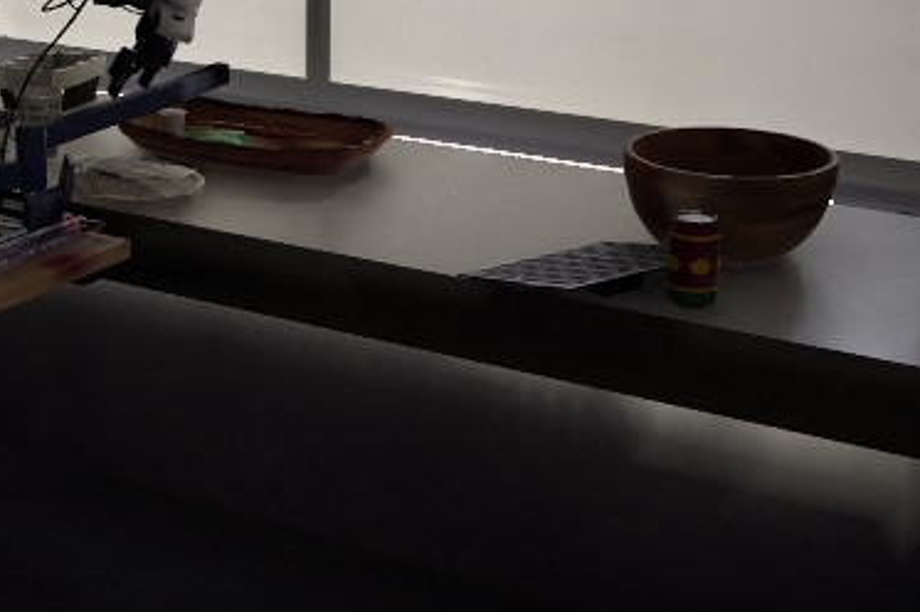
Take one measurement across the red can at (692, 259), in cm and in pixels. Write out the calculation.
True size ≈ 13.2 cm
Edges: (690, 308), (696, 209)
Apparent size = √((696 - 690)² + (308 - 209)²) = 99 px
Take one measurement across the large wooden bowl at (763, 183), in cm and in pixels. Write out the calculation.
True size ≈ 27.5 cm
Edges: (628, 196), (830, 196)
Apparent size = 830 - 628 = 202 px
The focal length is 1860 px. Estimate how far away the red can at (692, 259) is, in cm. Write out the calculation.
Depth = focal length × true size / apparent size = 1860 × 13.2 / 99 = 248.0 cm
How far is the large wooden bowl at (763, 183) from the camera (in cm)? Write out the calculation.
Depth = focal length × true size / apparent size = 1860 × 27.5 / 202 = 253.2 cm
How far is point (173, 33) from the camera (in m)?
3.099
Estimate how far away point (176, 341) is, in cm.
377.5
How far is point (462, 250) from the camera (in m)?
2.741
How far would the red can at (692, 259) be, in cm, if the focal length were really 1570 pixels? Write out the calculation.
Depth = focal length × true size / apparent size = 1570 × 13.2 / 99 = 209.3 cm
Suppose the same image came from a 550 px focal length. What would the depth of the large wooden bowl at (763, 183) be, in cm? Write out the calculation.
Depth = focal length × true size / apparent size = 550 × 27.5 / 202 = 74.9 cm
